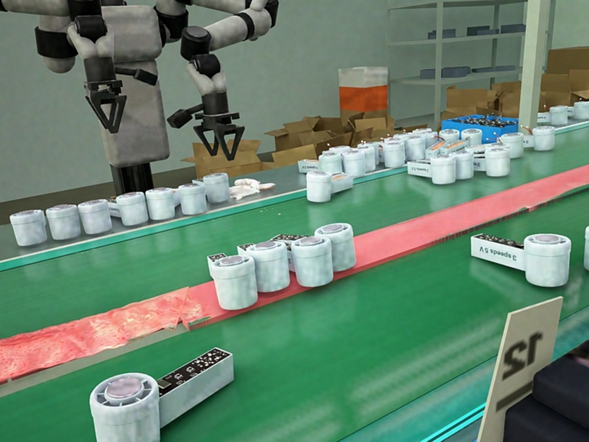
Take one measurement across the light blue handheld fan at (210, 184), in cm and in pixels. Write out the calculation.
True size ≈ 6.5 cm
Opposite edges: (209, 174), (213, 202)
Size in pixels = √((213 - 209)² + (202 - 174)²) = 28 px
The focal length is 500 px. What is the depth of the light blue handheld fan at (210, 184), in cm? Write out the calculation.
Depth = focal length · true size / size in pixels = 500 · 6.5 / 28 = 116.1 cm
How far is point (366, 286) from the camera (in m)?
0.731
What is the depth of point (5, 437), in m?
0.486
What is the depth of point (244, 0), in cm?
129.1
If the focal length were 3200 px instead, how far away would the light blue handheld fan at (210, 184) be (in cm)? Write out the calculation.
Depth = focal length · true size / size in pixels = 3200 · 6.5 / 28 = 742.9 cm
